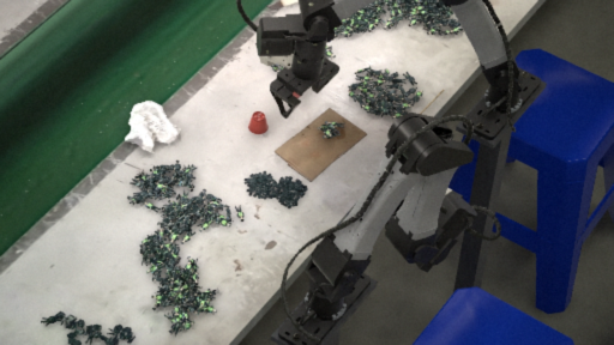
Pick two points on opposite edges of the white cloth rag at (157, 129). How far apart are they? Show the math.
Physical span ≈ 10.1 cm
Edge pixels: (130, 117), (177, 138)
Span in pixels = sqrt((177 - 130)^2 + (138 - 117)^2) = 51 px
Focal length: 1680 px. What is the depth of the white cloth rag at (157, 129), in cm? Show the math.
Depth = focal length * physical span / span in pixels = 1680 * 10.1 / 51 = 332.7 cm
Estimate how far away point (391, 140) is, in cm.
277.5
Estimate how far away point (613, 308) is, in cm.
390.7
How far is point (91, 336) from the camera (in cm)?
288.8
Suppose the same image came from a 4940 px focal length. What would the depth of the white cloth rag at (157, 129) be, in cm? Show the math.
Depth = focal length * physical span / span in pixels = 4940 * 10.1 / 51 = 978.3 cm
